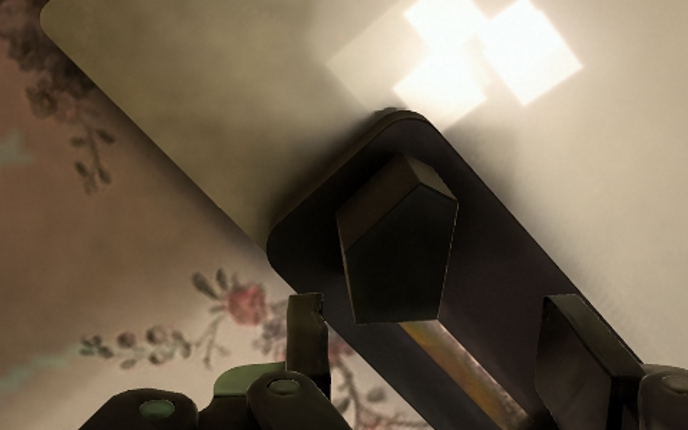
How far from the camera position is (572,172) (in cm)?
24.3

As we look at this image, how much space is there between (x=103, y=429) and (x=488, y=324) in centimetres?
15.2

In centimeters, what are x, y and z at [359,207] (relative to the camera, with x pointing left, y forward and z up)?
(-0.4, 21.2, 0.2)

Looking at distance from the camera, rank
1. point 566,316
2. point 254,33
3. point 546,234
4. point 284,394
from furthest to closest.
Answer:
point 546,234 > point 254,33 > point 566,316 > point 284,394

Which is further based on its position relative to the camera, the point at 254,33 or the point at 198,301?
the point at 198,301

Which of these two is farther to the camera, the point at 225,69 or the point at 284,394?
the point at 225,69

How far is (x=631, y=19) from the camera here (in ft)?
0.757

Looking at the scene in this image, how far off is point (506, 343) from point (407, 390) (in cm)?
3.3

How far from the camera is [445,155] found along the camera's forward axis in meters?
0.224

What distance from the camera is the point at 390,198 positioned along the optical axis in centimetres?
19.7

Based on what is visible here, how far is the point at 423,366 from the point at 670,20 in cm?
12.1

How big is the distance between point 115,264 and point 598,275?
0.149 metres

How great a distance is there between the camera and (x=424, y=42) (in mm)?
228

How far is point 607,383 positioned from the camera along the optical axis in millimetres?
134

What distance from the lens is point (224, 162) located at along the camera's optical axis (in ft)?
0.768

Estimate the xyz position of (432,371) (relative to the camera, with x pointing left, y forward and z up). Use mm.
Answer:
(-26, 243, -47)

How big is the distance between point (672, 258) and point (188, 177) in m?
0.150

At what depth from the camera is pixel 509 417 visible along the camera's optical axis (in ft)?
0.817

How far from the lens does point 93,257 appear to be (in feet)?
0.809

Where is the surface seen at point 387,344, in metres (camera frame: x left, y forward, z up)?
(-0.013, 0.239, -0.038)

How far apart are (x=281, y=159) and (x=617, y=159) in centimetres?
9.9

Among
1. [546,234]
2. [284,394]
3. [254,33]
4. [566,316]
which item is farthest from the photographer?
[546,234]
